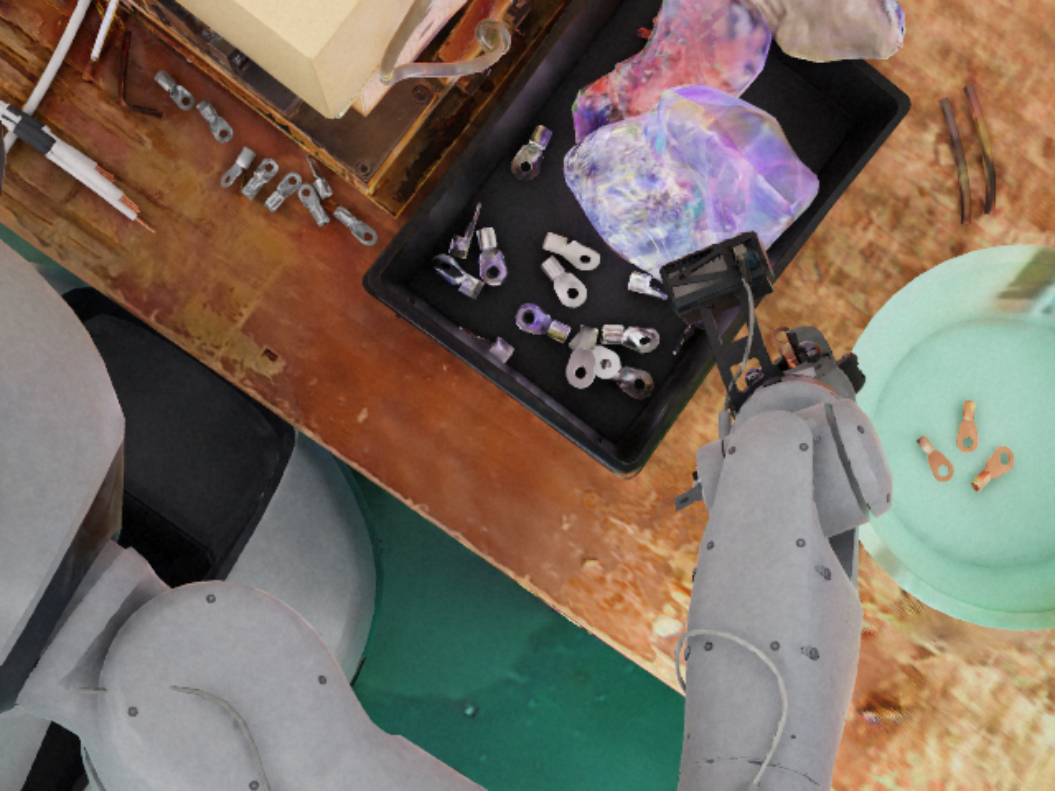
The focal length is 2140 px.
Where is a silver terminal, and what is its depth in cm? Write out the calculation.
Position in the image: (531, 155)
Edge pixels: (519, 179), (545, 127)
Span in the image = sqrt((545 - 519)**2 + (179 - 127)**2) = 58 px
Real span ~ 4.4 cm
Depth = focal length * real span / span in the image = 2140 * 4.4 / 58 = 162.3 cm
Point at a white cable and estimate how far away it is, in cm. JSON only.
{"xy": [103, 178], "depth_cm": 161.2}
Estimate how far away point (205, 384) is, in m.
2.10
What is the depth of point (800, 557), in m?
1.17
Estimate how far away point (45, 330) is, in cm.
105.9
